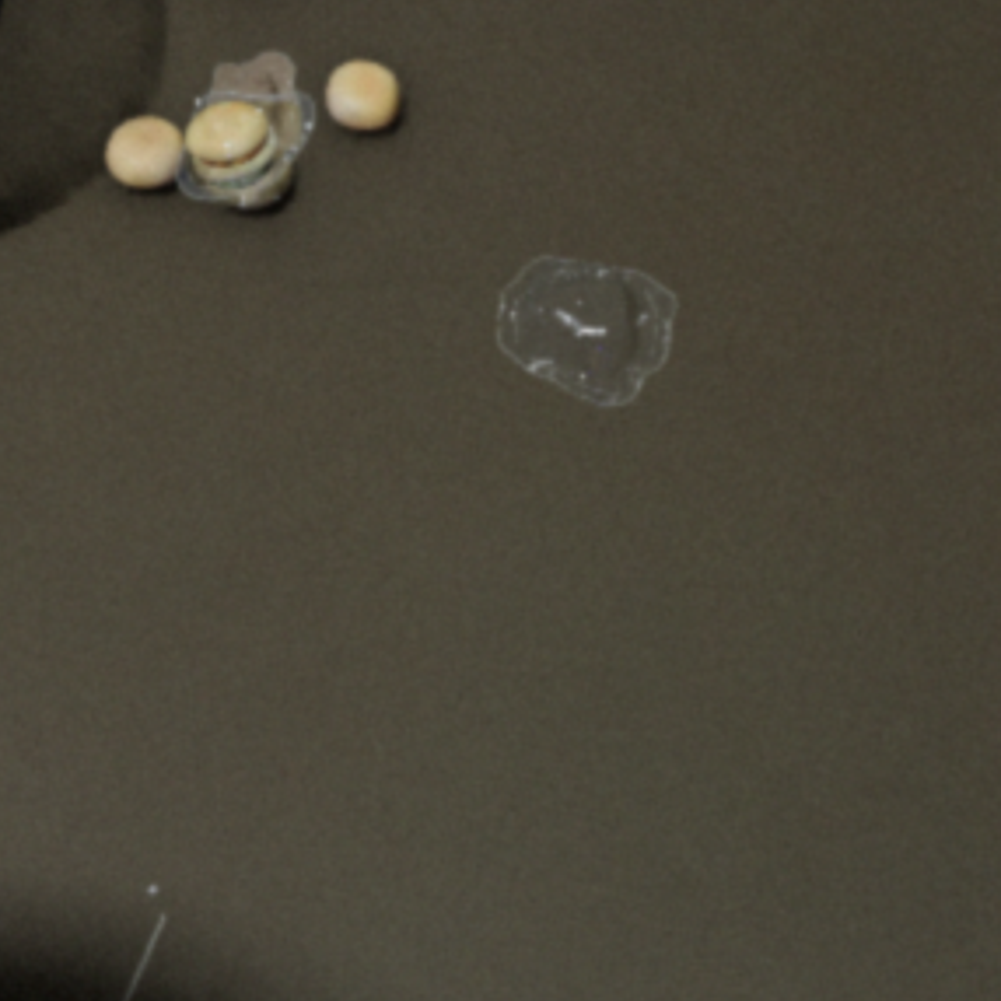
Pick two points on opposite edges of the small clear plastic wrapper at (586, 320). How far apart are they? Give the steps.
True size ≈ 3.6 cm
Opposite edges: (556, 381), (614, 266)
Size in pixels = √((614 - 556)² + (381 - 266)²) = 129 px
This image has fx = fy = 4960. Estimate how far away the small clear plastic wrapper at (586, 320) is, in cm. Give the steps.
Distance from the camera = focal length × true size / size in pixels = 4960 × 3.6 / 129 = 138.4 cm
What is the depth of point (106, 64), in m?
1.456
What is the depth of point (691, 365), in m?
1.382
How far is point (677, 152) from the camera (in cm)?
142.9
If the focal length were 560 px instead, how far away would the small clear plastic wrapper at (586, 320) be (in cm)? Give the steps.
Distance from the camera = focal length × true size / size in pixels = 560 × 3.6 / 129 = 15.6 cm
